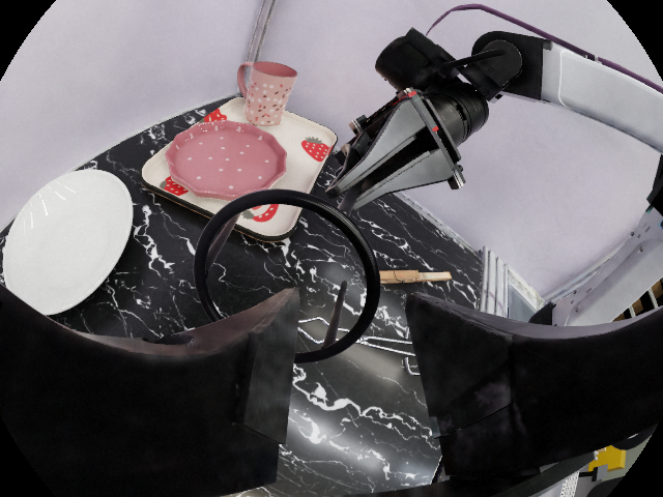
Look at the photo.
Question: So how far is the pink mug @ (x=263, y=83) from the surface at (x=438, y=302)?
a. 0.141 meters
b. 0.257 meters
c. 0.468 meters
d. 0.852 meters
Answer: c.

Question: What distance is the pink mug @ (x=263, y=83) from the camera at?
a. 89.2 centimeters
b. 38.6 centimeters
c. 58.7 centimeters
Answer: b.

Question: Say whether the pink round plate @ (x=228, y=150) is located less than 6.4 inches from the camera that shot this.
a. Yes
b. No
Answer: b.

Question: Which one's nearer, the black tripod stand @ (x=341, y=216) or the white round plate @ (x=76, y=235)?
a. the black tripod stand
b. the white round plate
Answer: a.

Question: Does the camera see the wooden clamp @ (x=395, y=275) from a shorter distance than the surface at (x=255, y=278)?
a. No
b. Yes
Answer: a.

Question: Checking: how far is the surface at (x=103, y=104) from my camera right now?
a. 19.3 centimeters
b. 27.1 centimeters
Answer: b.

